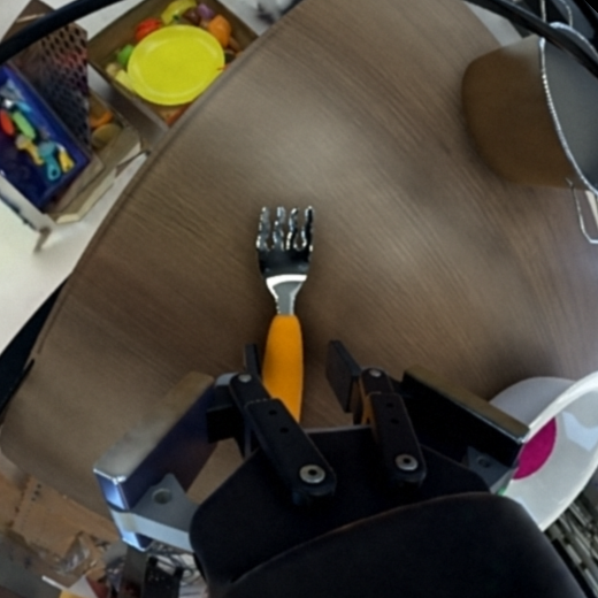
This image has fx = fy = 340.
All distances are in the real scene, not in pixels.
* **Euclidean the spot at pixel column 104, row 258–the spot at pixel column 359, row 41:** 17.6 cm
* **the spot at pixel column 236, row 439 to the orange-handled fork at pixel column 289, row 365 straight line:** 5.1 cm
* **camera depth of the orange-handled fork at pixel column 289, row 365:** 16.1 cm
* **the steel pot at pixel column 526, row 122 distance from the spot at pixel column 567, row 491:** 31.3 cm
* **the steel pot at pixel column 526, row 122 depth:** 12.4 cm
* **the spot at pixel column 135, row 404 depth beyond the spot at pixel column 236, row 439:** 5.1 cm
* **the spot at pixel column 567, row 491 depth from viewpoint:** 21.5 cm
